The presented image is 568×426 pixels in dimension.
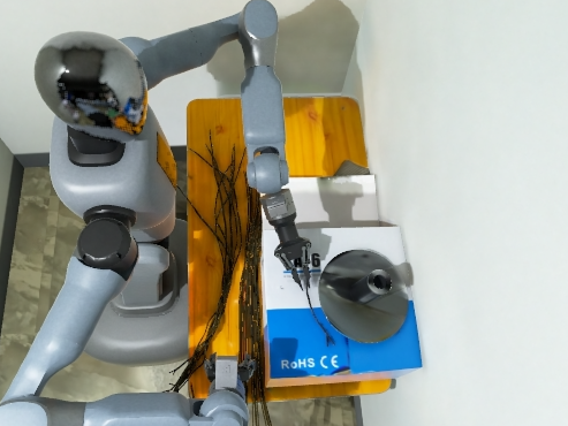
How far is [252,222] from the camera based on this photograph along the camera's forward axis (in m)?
1.705

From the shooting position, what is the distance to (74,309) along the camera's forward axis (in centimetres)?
101.0

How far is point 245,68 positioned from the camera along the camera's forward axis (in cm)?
132.8

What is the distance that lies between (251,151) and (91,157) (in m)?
0.370

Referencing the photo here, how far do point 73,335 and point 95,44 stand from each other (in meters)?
0.505

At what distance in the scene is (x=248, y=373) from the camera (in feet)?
4.012

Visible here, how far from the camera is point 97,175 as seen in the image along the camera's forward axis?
1073 mm

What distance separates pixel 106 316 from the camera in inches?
78.39

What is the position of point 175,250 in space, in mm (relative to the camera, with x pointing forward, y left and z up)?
(2102, 408, -141)

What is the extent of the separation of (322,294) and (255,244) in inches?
15.50

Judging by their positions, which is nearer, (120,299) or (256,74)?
(256,74)

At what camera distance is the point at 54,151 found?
1091 millimetres

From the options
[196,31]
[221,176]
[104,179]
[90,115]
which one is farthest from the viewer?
[221,176]

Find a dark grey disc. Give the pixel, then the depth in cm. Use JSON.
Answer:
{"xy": [364, 282], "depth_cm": 127.8}

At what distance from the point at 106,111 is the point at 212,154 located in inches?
33.73

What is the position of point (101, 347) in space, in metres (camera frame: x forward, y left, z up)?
(1.961, 0.643, -0.474)

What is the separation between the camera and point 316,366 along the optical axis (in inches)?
51.87

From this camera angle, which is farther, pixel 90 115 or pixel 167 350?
pixel 167 350
